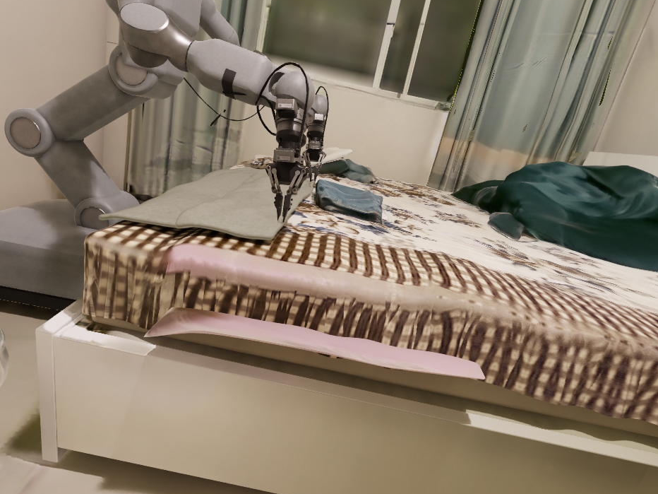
what is distance of the point at x=548, y=244 to the camera
Report lengths in centimeters. Leave out the unit.
154
Give me the range from the camera to the folded blue jeans seen at x=335, y=193. Report lengths in centimeters. Leave out the unit.
123
In this picture, how far from the camera is the point at x=99, y=166, in centimeters? Leave out the unit.
135
